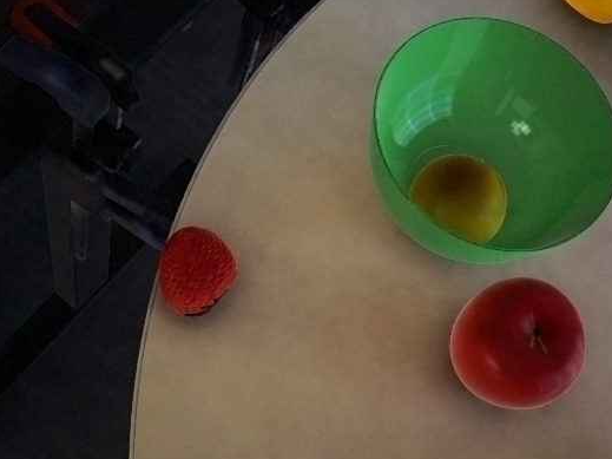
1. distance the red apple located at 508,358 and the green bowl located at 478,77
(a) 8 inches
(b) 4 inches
(a) 8 inches
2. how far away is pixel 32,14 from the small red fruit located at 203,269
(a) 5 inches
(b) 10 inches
(b) 10 inches
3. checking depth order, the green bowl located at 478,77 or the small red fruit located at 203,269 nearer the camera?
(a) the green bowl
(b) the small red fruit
(b) the small red fruit
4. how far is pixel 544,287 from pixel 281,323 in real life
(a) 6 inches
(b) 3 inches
(a) 6 inches
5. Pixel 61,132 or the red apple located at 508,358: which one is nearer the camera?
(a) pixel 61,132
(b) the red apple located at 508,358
(b) the red apple located at 508,358
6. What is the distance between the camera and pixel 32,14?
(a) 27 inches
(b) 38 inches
(a) 27 inches
